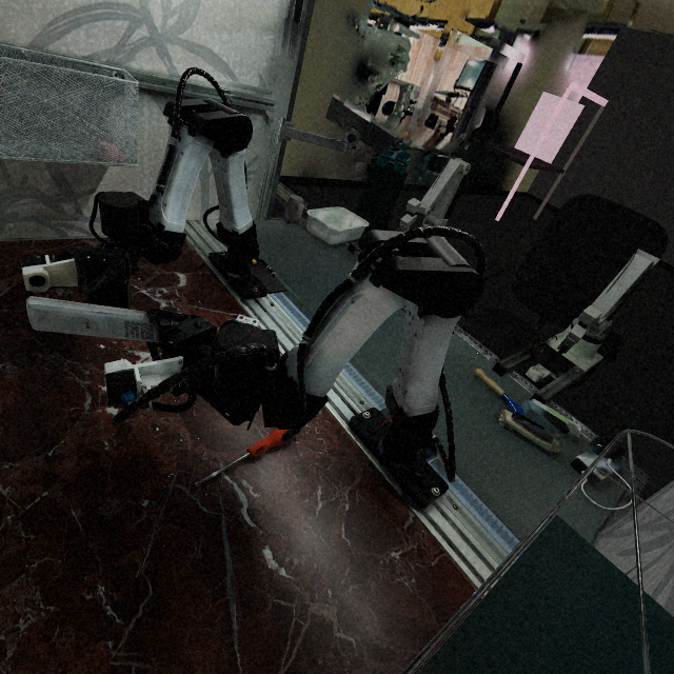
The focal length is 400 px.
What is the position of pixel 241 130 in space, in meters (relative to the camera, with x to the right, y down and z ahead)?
(-0.173, -0.376, 0.729)

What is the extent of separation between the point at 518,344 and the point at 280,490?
152.4 centimetres

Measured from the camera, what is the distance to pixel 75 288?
83.5cm

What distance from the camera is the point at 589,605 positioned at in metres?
0.24

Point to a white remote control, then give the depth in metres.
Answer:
[126,323], 0.564 metres

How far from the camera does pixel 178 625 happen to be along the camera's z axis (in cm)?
45.1

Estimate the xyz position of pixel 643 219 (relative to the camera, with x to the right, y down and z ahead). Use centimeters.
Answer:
(126.2, -48.3, 164.9)

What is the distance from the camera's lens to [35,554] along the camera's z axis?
1.519ft

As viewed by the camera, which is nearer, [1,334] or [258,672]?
[258,672]

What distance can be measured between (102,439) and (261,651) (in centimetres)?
36.0

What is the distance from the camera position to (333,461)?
2.243 ft

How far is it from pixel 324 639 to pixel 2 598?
0.35 m

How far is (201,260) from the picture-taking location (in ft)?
3.48

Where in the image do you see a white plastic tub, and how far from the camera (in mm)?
[326,218], 1472 mm

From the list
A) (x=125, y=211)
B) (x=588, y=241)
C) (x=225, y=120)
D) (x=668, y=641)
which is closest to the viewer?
(x=668, y=641)

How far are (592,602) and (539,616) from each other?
0.04 metres

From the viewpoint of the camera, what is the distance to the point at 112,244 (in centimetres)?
66.1

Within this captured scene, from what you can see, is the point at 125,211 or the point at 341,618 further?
the point at 125,211

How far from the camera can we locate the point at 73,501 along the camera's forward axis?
0.52 meters
